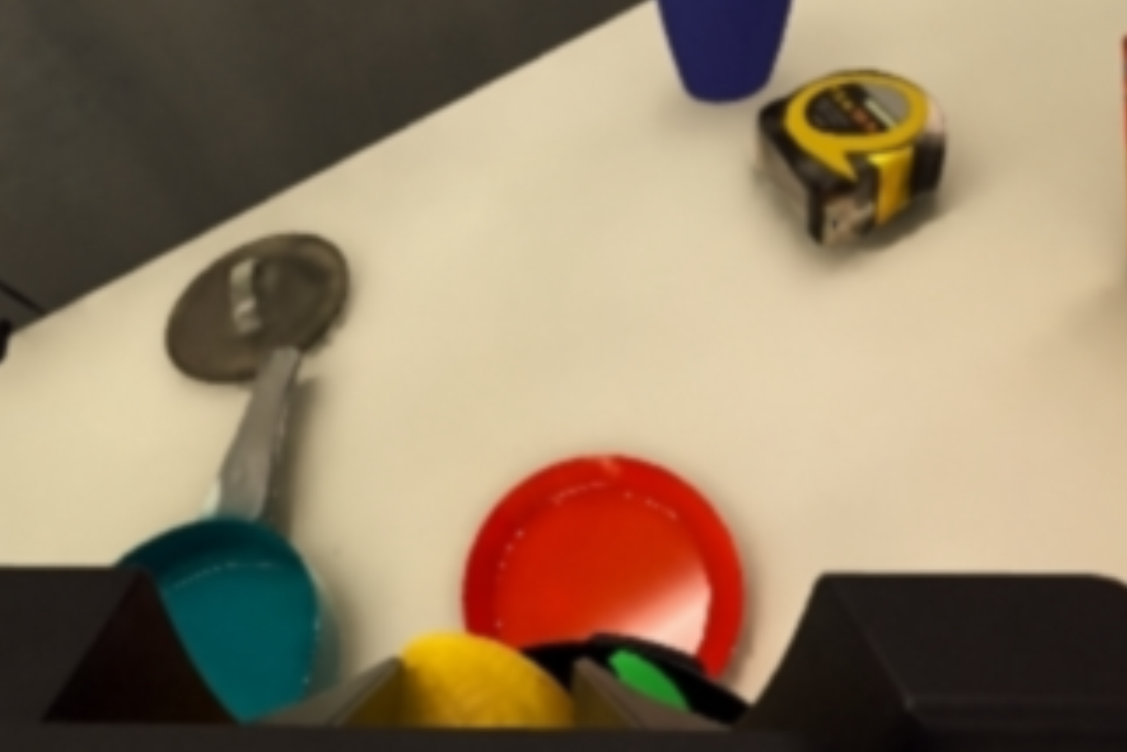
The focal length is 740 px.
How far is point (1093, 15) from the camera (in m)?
0.405
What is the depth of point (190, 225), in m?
0.793
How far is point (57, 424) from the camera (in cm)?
40.4
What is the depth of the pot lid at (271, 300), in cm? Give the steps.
Actual size ≈ 10.9 cm
Opposite edges: (168, 353), (345, 264)
Size in the image = √((345 − 168)² + (353 − 264)²) = 198 px
Depth = focal length × actual size / size in the image = 740 × 10.9 / 198 = 40.7 cm
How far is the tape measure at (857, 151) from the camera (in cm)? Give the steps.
Actual size ≈ 7.5 cm
Opposite edges: (814, 80), (894, 212)
Size in the image = √((894 − 814)² + (212 − 80)²) = 154 px
Depth = focal length × actual size / size in the image = 740 × 7.5 / 154 = 36.0 cm
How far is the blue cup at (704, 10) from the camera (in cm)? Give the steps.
Actual size ≈ 6.8 cm
Opposite edges: (658, 10), (790, 10)
Size in the image = 790 − 658 = 132 px
Depth = focal length × actual size / size in the image = 740 × 6.8 / 132 = 38.1 cm
